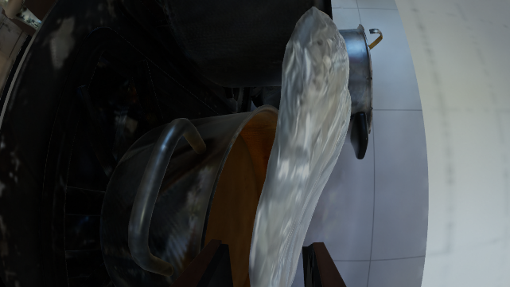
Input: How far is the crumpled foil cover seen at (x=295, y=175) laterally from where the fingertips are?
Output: 1.1 centimetres to the right
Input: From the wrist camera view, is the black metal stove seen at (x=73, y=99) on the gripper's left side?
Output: Yep
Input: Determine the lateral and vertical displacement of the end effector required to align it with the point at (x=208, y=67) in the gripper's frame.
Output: 8.3 centimetres to the left; 12.7 centimetres up
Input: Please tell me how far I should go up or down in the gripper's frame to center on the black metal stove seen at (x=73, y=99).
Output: 7.7 centimetres up
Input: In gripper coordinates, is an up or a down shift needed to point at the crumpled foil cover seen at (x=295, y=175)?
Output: Up
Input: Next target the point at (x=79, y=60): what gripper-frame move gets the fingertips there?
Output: 15.6 centimetres to the left; 10.9 centimetres up; 4.1 centimetres forward
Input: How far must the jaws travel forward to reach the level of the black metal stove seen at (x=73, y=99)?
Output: 4.0 centimetres
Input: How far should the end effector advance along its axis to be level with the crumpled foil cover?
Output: 1.7 centimetres
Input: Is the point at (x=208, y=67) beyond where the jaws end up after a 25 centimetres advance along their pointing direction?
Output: Nope
